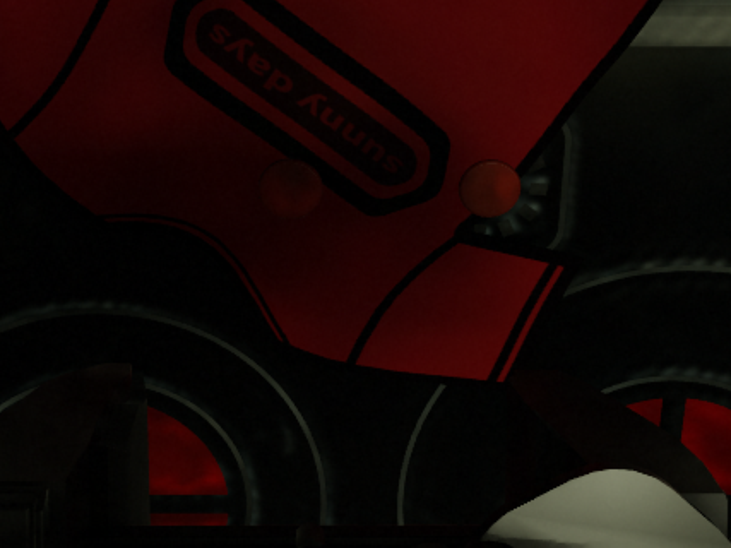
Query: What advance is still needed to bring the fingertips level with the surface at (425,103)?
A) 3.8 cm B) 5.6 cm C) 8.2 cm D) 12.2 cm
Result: A) 3.8 cm
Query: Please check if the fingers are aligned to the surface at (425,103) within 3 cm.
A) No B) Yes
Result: A) No
